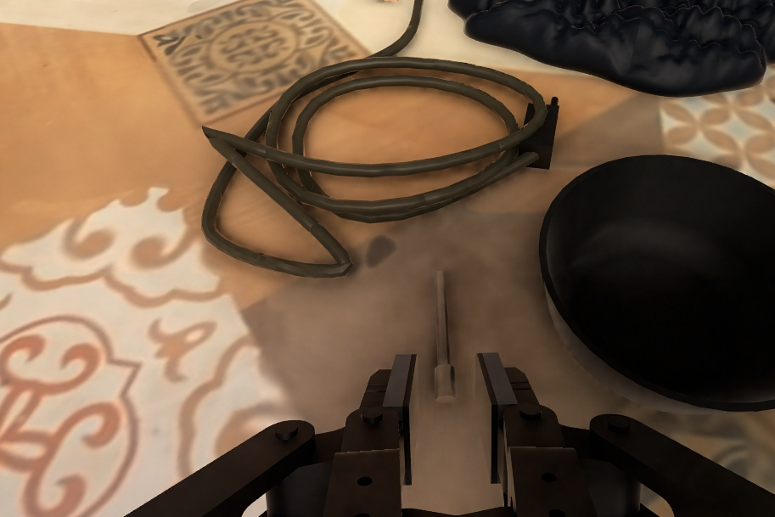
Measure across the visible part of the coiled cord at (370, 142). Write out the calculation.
Actual span ≈ 17.5 cm
Edges: (202, 230), (504, 73)
Apparent span = sqrt((504 - 202)^2 + (230 - 73)^2) = 340 px
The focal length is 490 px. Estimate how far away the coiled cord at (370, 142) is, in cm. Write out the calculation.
Distance from the camera = focal length * actual span / apparent span = 490 * 17.5 / 340 = 25.2 cm
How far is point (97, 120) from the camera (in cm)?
27.4
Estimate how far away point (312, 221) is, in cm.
21.2
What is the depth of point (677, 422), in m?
0.178
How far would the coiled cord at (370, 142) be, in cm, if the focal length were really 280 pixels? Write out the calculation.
Distance from the camera = focal length * actual span / apparent span = 280 * 17.5 / 340 = 14.4 cm
